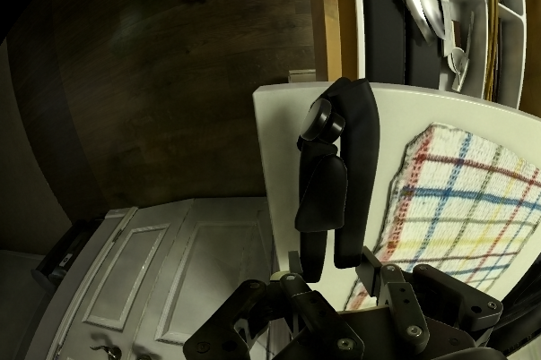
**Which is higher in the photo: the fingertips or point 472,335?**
the fingertips

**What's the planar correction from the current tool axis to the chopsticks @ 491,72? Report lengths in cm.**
right 27.1; up 22.7

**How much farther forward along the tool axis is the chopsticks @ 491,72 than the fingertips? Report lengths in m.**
0.078

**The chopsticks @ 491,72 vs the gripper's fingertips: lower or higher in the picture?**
higher

